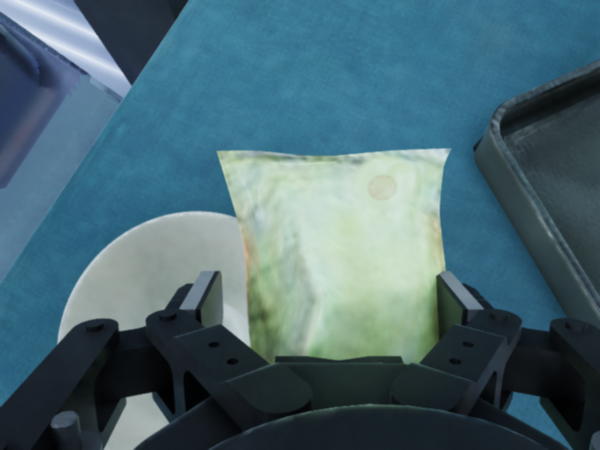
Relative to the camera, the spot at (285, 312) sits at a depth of 15.8 cm.
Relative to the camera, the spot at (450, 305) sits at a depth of 15.2 cm.
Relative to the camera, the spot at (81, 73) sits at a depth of 49.2 cm.
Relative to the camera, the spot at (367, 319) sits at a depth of 14.5 cm.
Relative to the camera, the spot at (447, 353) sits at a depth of 10.4 cm.
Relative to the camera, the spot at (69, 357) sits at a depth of 11.2 cm.
